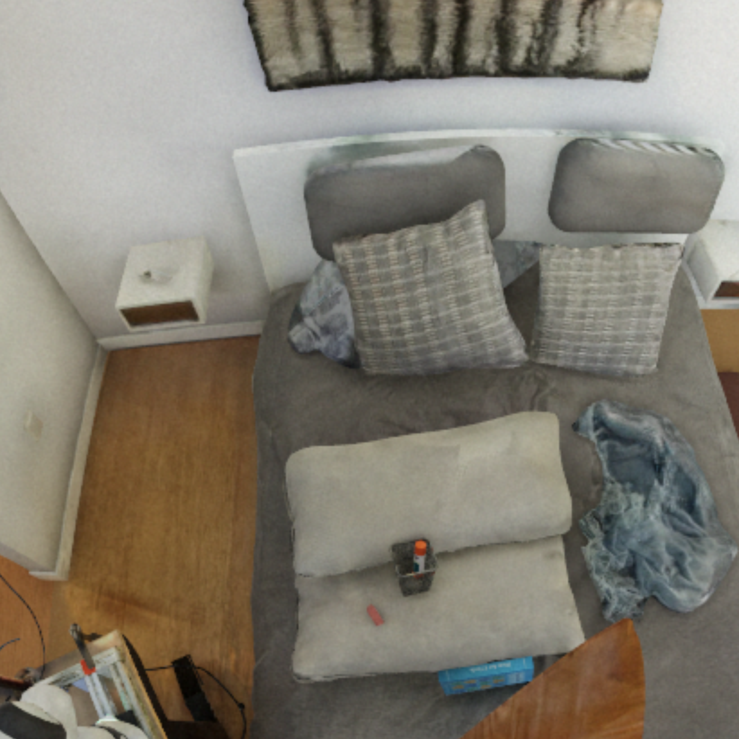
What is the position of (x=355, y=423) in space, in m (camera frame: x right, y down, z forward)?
(-0.044, 0.166, 1.823)

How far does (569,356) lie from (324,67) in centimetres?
117.0

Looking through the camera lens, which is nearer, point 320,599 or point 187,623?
point 320,599

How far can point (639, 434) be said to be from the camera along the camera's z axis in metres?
1.71

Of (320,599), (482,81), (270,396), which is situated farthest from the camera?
(270,396)

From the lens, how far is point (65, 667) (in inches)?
47.31

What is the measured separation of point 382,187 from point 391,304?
34.6 centimetres

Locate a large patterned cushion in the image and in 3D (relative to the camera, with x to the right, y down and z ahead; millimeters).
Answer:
(443, 274), at (208, -269, 1659)

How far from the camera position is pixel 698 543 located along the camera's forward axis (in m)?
1.48

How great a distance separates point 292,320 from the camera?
2015 mm

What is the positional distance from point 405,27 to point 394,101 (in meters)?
0.27

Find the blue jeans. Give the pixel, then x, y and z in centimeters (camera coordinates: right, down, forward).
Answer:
(649, 531), at (79.7, 44.3, 151.1)

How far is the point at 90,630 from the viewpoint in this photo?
1.96m

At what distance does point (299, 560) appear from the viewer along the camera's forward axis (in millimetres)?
1342

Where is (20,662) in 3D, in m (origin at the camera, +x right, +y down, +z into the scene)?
(-1.387, 1.151, 1.877)

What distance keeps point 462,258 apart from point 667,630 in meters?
1.21

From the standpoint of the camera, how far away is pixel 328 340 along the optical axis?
1920mm

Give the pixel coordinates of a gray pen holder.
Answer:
(412, 587)

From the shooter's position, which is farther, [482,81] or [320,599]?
[482,81]

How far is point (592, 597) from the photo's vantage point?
148.1cm

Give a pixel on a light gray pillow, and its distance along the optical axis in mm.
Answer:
(480,624), 1305 mm
